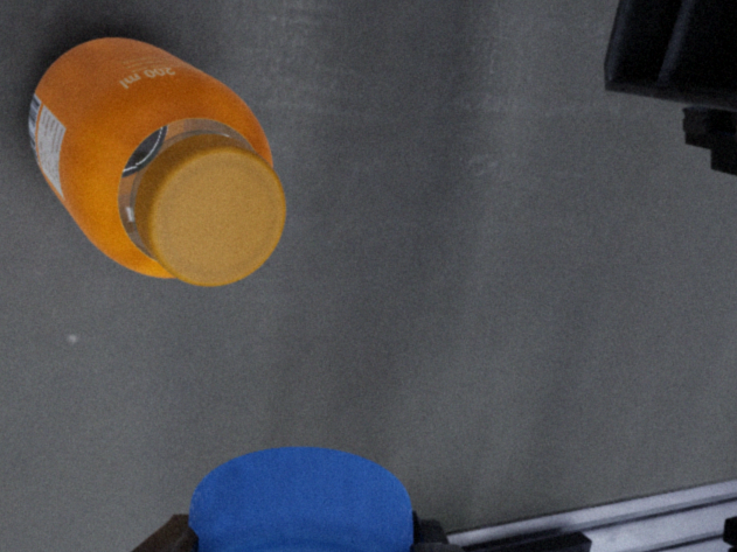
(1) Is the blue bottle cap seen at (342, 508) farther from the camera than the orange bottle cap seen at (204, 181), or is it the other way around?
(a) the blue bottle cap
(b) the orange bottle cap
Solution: (b) the orange bottle cap
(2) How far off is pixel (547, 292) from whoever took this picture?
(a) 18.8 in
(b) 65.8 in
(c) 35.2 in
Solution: (a) 18.8 in
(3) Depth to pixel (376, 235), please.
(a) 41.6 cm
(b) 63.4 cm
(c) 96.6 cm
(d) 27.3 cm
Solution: (a) 41.6 cm
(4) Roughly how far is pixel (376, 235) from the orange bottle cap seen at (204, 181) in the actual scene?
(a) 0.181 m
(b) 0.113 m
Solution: (a) 0.181 m
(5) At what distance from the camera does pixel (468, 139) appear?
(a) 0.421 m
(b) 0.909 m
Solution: (a) 0.421 m
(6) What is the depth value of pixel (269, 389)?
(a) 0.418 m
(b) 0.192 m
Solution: (a) 0.418 m
